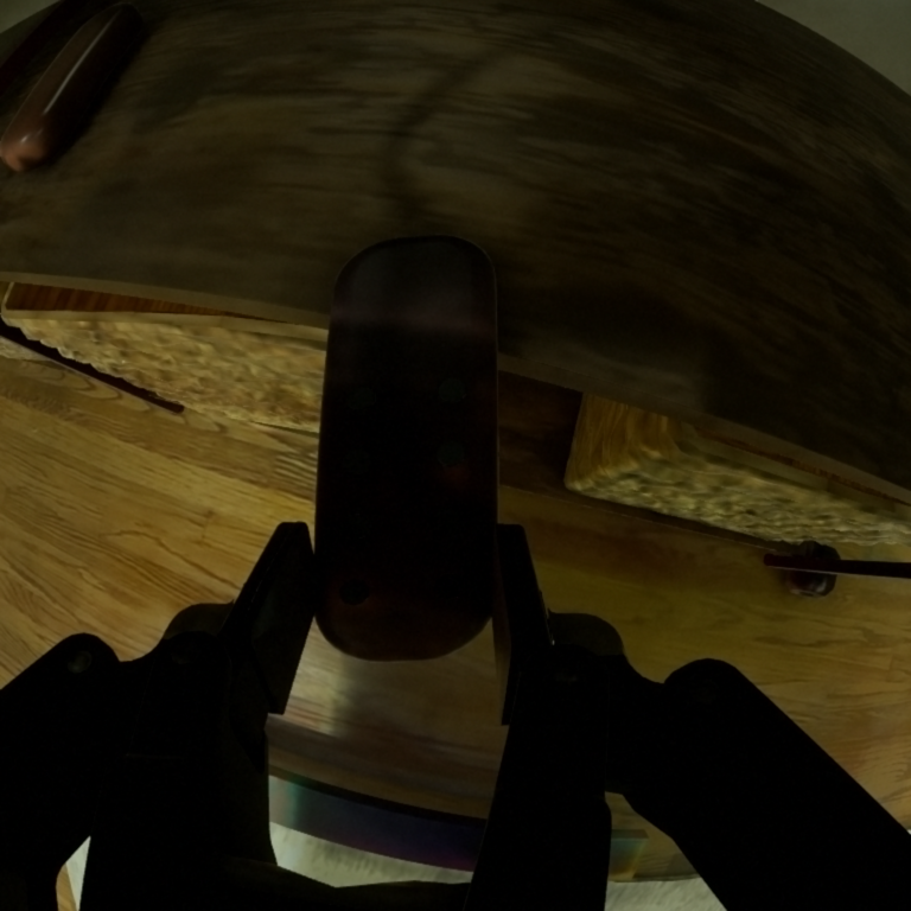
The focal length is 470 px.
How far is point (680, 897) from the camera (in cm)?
45.8
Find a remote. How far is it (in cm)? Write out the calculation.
Position in the image: (424, 403)
Endpoints: (317, 448), (497, 448)
Size in the image = 497 - 317 = 180 px
Real size ≈ 4.1 cm
Depth = focal length * real size / size in the image = 470 * 4.1 / 180 = 10.7 cm
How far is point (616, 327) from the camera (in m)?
0.132
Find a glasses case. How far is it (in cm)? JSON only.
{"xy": [44, 116], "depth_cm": 12.8}
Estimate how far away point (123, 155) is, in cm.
14.9
